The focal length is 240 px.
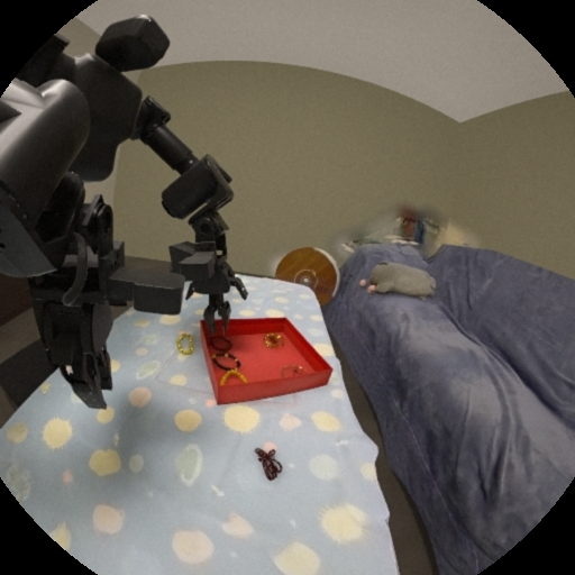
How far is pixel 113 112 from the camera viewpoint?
0.333 m

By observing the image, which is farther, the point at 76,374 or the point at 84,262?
the point at 76,374

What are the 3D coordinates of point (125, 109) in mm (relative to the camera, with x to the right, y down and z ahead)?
(-394, -432, 364)

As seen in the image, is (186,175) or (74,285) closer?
(74,285)

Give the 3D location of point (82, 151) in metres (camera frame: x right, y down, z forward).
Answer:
(-0.430, -0.286, 0.305)

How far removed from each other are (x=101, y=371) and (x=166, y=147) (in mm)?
626

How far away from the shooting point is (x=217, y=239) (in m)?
0.490

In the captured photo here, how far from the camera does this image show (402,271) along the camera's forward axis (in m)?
1.346

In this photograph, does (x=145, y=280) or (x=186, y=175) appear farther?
(x=186, y=175)

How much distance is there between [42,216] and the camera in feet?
0.391

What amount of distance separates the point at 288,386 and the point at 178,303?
12.08 inches

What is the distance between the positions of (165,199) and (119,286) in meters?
0.280

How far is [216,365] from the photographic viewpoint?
48.3 centimetres

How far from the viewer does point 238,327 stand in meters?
0.612

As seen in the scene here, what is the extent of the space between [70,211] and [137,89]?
558 mm

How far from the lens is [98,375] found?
200 mm

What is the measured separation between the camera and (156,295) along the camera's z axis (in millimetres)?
190
